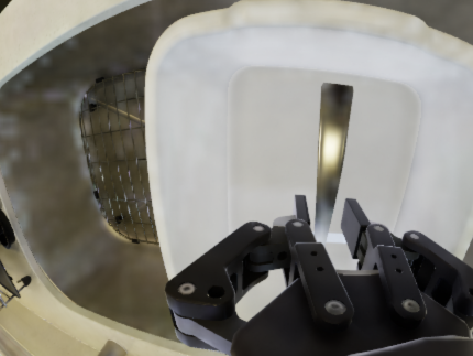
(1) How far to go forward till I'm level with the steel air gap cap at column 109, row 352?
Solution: 4.2 centimetres
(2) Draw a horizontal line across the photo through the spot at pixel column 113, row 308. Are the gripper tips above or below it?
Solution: above
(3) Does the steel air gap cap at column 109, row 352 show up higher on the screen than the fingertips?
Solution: no
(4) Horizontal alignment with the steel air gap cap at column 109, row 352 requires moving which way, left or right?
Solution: left
